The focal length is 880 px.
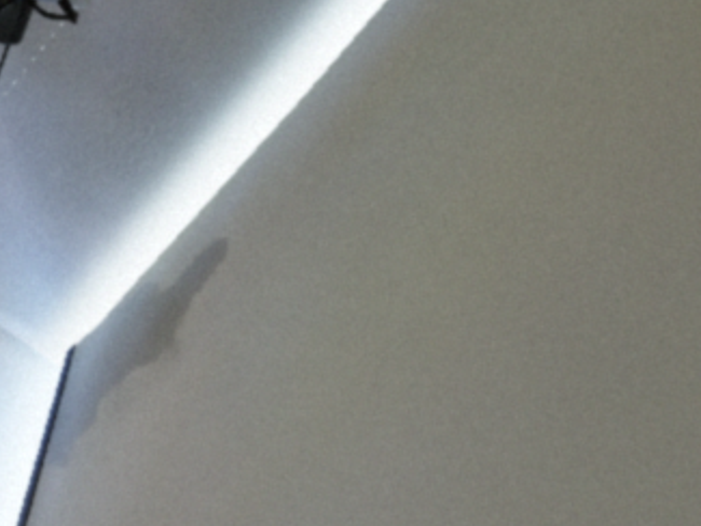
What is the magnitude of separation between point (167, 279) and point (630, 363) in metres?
0.763

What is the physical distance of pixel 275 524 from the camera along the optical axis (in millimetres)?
549

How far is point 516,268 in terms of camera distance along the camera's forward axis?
0.531 metres

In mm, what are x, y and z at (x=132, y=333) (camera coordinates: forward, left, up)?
(1060, 265, -86)

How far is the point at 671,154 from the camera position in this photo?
1.615ft

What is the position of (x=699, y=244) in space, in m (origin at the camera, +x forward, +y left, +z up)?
(0.435, -0.158, 0.010)

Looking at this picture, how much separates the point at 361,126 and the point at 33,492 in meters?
0.533

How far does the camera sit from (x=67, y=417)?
1.046m

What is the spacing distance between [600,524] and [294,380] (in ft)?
1.009

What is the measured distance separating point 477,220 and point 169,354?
42.2 cm

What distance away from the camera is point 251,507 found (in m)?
0.583

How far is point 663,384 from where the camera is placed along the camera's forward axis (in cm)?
39.8

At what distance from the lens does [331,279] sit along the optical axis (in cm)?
71.5

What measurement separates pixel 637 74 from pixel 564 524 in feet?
0.978

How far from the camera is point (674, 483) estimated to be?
364mm

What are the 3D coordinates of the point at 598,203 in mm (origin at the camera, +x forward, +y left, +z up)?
(512, -134, 34)

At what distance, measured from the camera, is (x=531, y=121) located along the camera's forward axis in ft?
2.065

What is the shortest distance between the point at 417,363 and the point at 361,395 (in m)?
0.047
